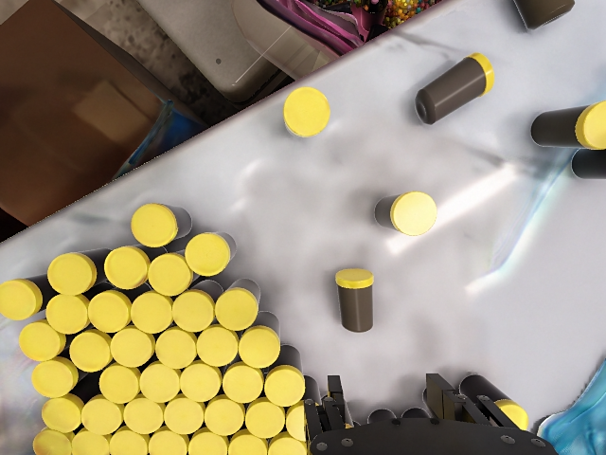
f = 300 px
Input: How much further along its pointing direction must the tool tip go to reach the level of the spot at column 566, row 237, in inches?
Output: 3.4 in ahead.
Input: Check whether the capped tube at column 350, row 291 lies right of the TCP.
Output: No
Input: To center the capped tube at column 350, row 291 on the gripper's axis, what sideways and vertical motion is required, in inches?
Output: It's 0.4 in left and 1.9 in up in the gripper's frame.
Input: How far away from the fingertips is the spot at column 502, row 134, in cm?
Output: Estimated at 22.6 cm.
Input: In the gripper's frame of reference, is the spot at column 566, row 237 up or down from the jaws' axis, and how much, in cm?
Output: The gripper's vertical error to the spot at column 566, row 237, expressed in its own frame, is 9.4 cm up.
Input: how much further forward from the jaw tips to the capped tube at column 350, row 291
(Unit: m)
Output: Roughly 0.066 m.
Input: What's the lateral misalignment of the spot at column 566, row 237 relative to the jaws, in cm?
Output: Estimate: 18.5 cm right.
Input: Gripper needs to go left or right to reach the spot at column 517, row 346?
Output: Should be right.
